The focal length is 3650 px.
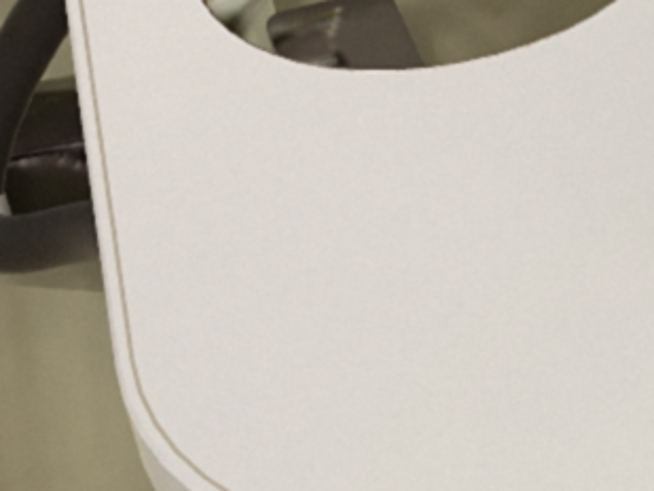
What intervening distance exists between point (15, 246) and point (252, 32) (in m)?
0.104

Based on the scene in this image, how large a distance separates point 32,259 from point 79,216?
0.038 meters

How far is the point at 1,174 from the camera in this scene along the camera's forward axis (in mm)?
966

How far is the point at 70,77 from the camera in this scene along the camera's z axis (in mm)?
1002

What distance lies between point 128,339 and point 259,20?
482mm

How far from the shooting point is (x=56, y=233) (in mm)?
921

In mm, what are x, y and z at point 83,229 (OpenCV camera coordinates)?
(-60, -4, 898)

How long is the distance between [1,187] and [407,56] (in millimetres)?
113

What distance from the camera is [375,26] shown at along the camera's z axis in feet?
3.212

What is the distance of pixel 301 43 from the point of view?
3.214 feet

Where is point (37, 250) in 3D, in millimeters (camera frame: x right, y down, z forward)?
(-74, 1, 934)

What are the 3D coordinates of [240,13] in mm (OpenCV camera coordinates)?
(-24, -63, 1000)

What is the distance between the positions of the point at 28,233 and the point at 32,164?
0.046m

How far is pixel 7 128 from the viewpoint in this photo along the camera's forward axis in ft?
3.132

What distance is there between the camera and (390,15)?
3.220 ft

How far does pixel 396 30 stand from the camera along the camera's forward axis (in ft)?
3.201

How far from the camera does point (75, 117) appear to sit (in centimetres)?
98.7

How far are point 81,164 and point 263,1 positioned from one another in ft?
0.232
